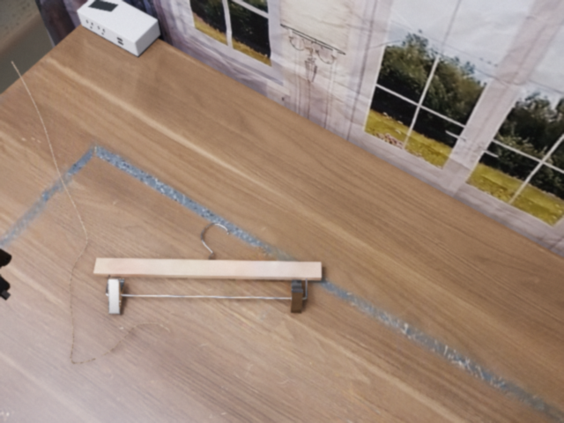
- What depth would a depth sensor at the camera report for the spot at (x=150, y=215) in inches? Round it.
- about 36 in
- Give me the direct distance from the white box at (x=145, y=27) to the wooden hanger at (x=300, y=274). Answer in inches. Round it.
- about 22 in
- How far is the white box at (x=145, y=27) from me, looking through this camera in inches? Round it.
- about 42 in
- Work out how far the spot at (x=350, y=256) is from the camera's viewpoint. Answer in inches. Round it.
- about 36 in
